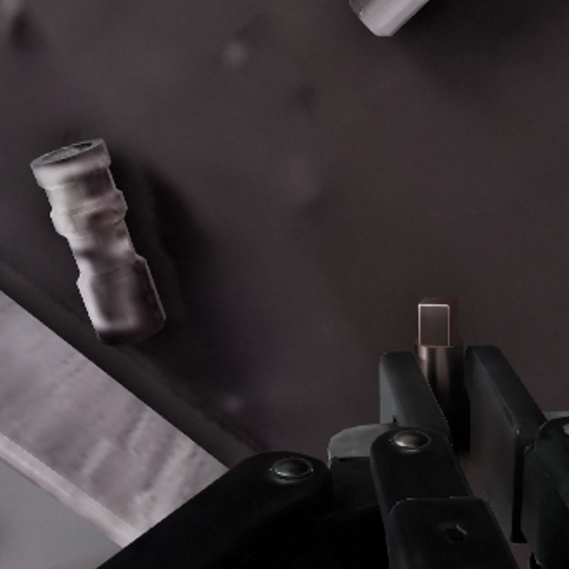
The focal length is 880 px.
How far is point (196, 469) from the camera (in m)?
0.223
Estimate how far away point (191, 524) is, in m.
0.110
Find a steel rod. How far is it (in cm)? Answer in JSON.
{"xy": [383, 11], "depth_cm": 16.6}
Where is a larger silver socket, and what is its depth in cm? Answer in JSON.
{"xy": [108, 279], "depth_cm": 19.9}
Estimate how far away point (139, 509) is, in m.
0.196
